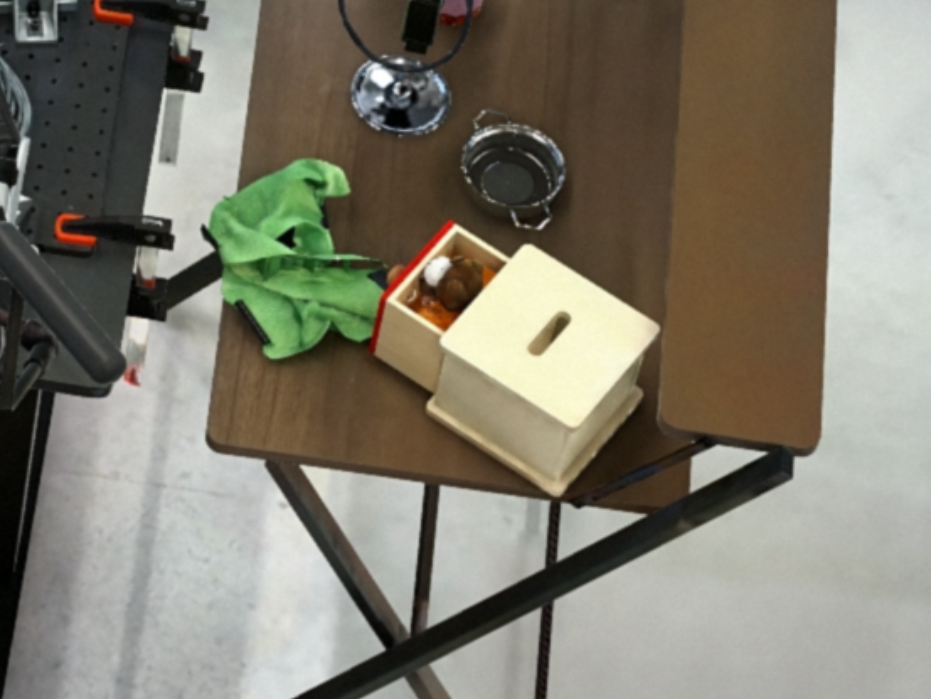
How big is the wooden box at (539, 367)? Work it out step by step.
Physical size ≈ 25.6 cm
Edge pixels: (390, 270), (622, 421)
Size in pixels = √((622 - 390)² + (421 - 270)²) = 277 px
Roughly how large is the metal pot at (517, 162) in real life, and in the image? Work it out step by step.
Physical size ≈ 9.8 cm
Edge pixels: (463, 152), (560, 186)
Size in pixels = √((560 - 463)² + (186 - 152)²) = 103 px
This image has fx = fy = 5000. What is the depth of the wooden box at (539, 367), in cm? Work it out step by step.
Depth = focal length × physical size / size in pixels = 5000 × 25.6 / 277 = 462.1 cm
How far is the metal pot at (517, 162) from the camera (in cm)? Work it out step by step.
Depth = focal length × physical size / size in pixels = 5000 × 9.8 / 103 = 475.7 cm
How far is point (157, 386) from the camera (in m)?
5.459
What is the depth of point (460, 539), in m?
5.384
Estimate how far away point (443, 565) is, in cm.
536.3
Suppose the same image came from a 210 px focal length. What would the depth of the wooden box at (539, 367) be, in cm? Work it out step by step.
Depth = focal length × physical size / size in pixels = 210 × 25.6 / 277 = 19.4 cm
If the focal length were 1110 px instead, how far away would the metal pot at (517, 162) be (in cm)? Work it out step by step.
Depth = focal length × physical size / size in pixels = 1110 × 9.8 / 103 = 105.6 cm
